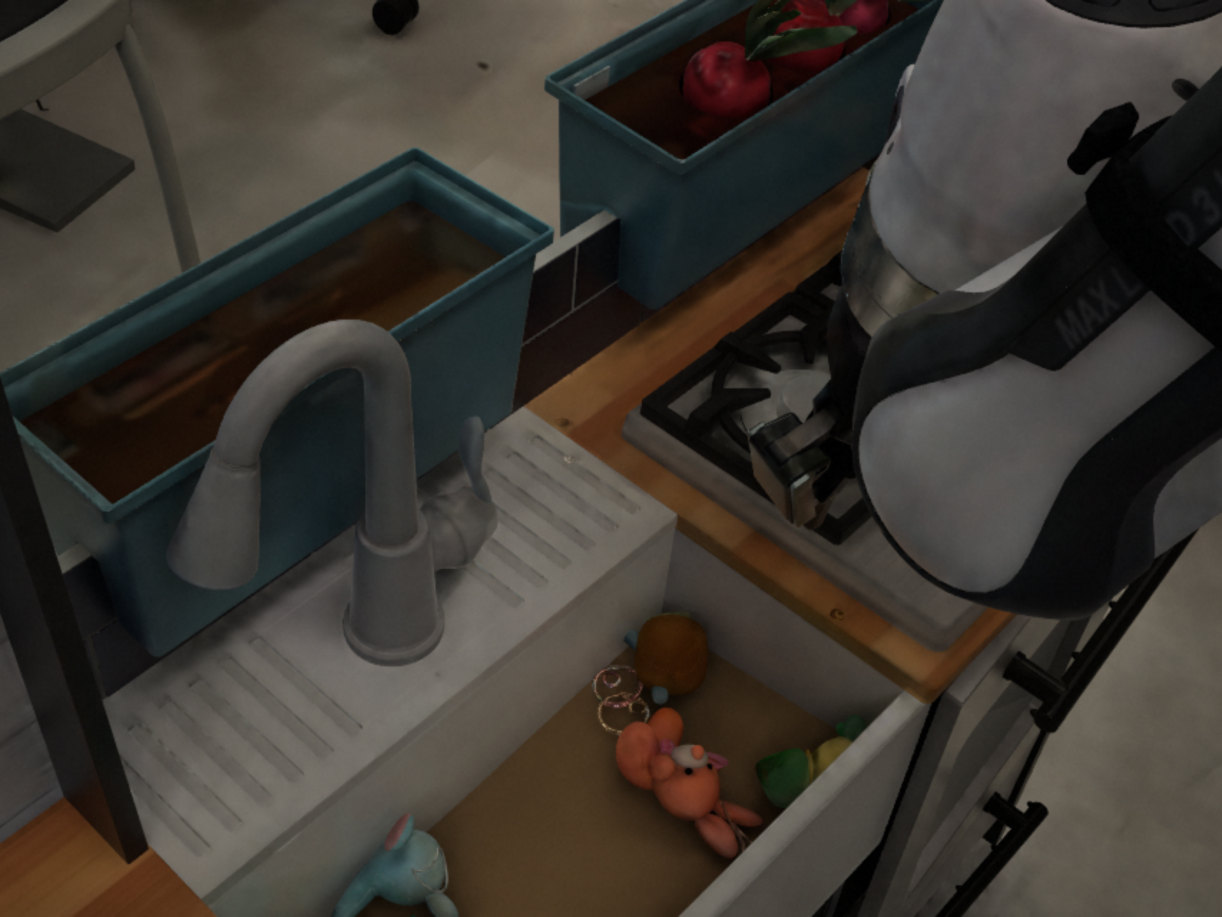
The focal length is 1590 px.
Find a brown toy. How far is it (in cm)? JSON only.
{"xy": [668, 656], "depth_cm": 86.9}
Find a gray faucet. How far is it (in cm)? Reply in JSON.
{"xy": [384, 598], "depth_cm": 75.4}
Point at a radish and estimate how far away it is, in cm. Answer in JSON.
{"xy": [709, 79], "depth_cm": 86.5}
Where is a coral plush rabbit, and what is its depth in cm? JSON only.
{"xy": [641, 755], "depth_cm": 81.9}
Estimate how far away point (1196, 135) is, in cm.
33.0
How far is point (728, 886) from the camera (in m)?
0.719
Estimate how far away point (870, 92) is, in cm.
93.7
